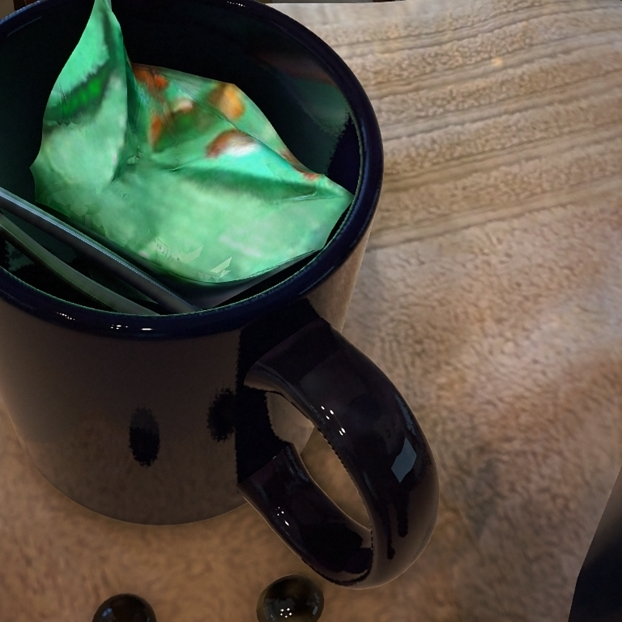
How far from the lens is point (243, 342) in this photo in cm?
14.7

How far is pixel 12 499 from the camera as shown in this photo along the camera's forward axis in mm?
217

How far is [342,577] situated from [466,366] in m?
0.082

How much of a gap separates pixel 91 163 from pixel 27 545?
0.097m

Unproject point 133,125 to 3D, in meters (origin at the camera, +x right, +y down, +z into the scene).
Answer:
(-0.034, -0.036, 0.172)

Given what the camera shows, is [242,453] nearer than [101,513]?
Yes

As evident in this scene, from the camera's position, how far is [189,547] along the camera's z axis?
0.712 ft

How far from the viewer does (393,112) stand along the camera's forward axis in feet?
0.971

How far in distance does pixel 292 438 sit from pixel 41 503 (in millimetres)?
65

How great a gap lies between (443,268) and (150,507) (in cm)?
11.4

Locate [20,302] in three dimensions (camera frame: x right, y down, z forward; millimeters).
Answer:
(-45, -1, 139)

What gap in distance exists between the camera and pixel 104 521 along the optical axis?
21.8 cm

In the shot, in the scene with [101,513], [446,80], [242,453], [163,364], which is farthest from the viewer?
[446,80]

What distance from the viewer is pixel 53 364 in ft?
0.497

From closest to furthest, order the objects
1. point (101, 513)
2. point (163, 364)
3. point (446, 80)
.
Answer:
point (163, 364) < point (101, 513) < point (446, 80)

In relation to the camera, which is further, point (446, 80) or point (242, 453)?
point (446, 80)

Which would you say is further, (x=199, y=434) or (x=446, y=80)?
(x=446, y=80)

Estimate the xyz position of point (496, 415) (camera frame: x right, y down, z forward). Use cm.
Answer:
(5.0, 2.8, 24.0)

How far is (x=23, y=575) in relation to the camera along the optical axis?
20.7cm

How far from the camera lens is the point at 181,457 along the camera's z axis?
0.181 meters

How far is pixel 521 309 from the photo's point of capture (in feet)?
0.856

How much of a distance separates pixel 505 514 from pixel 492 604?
0.022 meters

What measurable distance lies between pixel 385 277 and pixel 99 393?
0.407 ft
